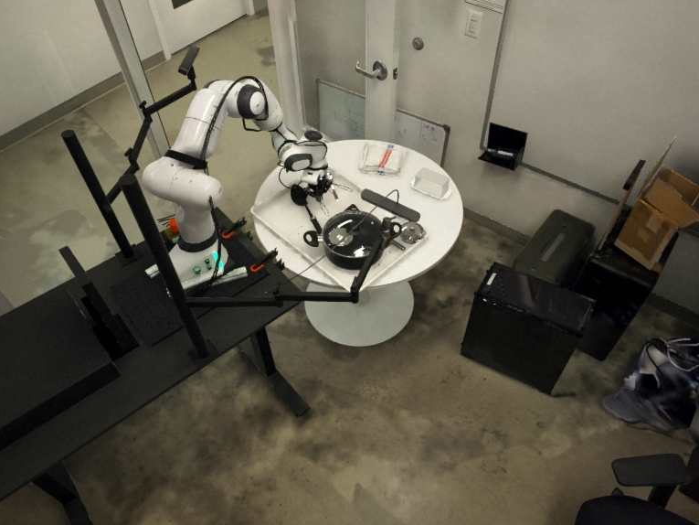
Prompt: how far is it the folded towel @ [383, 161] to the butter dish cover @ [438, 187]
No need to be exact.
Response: 0.3 m

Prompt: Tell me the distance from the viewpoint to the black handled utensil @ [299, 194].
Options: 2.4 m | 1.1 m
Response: 2.4 m

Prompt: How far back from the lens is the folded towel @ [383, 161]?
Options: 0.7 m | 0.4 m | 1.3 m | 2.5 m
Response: 2.5 m

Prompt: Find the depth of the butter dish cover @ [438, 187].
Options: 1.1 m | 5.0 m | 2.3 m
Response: 2.3 m

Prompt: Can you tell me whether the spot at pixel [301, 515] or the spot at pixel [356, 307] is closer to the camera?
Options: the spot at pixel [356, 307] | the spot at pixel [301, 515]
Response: the spot at pixel [301, 515]

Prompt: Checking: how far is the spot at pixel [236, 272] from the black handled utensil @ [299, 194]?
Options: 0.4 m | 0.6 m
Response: 0.6 m

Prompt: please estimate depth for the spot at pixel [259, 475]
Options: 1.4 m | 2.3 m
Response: 2.3 m

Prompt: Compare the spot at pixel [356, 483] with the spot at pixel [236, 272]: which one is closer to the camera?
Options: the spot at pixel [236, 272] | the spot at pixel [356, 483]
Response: the spot at pixel [236, 272]

